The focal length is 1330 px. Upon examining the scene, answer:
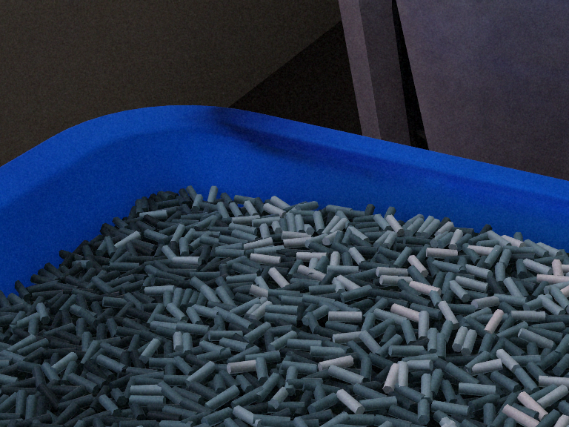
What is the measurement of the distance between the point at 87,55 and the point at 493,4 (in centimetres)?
156.4

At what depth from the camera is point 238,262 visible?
38.5cm

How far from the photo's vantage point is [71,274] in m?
0.39

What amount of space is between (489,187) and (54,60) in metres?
1.54

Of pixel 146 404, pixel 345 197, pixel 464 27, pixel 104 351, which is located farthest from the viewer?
pixel 464 27

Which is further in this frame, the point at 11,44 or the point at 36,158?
the point at 11,44

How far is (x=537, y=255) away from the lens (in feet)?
1.24

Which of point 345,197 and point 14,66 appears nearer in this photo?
point 345,197

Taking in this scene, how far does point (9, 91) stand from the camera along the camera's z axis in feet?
5.87

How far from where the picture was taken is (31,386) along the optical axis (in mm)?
338

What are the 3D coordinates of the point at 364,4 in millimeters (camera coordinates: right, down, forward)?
(31, -81, 516)

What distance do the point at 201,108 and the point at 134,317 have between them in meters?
0.11

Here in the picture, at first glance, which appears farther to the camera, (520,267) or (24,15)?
(24,15)

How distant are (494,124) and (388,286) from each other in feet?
0.38

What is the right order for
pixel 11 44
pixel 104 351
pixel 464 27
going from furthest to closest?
pixel 11 44
pixel 464 27
pixel 104 351

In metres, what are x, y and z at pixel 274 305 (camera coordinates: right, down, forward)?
(-0.003, 0.024, 0.355)

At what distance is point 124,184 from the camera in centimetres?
43.1

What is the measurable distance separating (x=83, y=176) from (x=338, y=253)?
3.54 inches

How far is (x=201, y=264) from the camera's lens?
39.1cm

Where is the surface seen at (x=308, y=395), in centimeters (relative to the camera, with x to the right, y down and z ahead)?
(0.6, 4.3, 31.6)

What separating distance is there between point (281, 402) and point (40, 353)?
0.07m

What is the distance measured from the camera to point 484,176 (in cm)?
40.3

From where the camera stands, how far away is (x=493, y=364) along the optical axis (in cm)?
32.4
